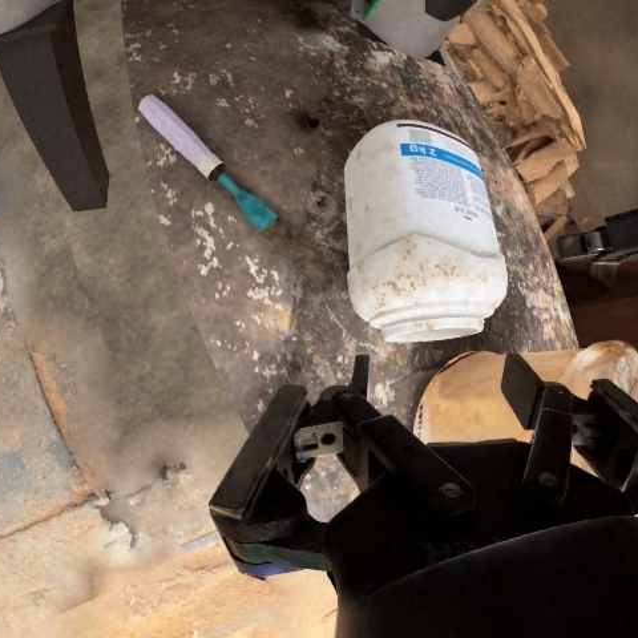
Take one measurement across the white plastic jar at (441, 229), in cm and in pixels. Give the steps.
Physical size ~ 12.1 cm
Opposite edges: (347, 232), (494, 228)
Apparent size = sqrt((494 - 347)**2 + (232 - 228)**2) = 147 px
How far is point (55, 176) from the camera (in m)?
0.514
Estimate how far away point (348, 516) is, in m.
0.070
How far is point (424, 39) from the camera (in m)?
0.393
